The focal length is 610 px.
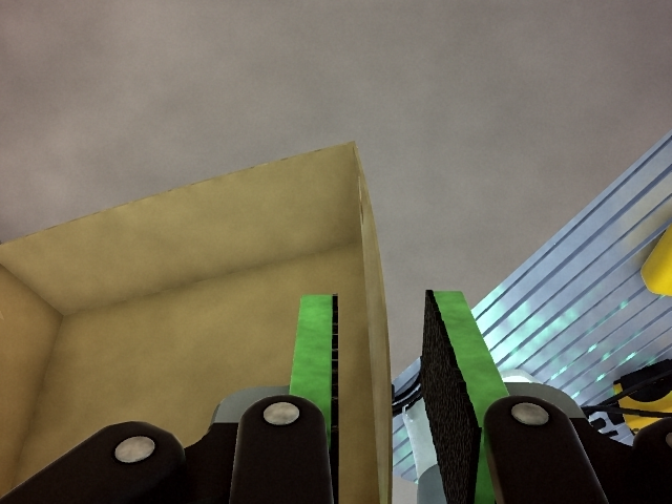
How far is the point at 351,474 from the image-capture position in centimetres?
15.7

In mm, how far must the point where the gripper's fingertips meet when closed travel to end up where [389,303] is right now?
266

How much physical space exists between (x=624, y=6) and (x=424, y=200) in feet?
0.428

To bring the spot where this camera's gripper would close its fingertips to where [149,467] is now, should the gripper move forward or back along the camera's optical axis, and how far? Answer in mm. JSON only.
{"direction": "back", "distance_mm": 55}

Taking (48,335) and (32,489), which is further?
(48,335)

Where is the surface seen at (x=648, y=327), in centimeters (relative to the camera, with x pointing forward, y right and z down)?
(57.7, 29.6, 7.1)

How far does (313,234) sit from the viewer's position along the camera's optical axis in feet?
0.669

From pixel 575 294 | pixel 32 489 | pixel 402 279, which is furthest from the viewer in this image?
pixel 575 294

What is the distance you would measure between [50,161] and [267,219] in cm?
18.9

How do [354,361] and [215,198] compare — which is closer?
[354,361]

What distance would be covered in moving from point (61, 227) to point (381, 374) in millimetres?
131

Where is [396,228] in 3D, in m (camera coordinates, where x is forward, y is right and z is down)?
(0.350, 0.035, -0.014)

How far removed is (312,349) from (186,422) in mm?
96

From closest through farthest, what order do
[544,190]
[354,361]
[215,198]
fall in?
[354,361] < [215,198] < [544,190]

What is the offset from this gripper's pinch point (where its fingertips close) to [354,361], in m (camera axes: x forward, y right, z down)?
(0.048, -0.004, 0.013)

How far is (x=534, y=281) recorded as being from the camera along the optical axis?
1.793 ft

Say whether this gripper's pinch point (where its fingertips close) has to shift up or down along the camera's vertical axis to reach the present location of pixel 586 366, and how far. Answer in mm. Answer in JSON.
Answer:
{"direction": "down", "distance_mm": 98}

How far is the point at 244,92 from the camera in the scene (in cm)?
29.8

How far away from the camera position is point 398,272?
374 millimetres

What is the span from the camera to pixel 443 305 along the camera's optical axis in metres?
0.119

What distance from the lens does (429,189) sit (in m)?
0.331

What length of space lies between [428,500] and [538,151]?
388 millimetres

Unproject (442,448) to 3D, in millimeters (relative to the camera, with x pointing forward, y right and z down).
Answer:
(106, 19, 34)

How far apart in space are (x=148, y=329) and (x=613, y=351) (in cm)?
52.2

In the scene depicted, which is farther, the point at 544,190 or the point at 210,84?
the point at 544,190

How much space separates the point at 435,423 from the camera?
0.374 ft

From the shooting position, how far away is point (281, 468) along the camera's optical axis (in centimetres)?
7.3
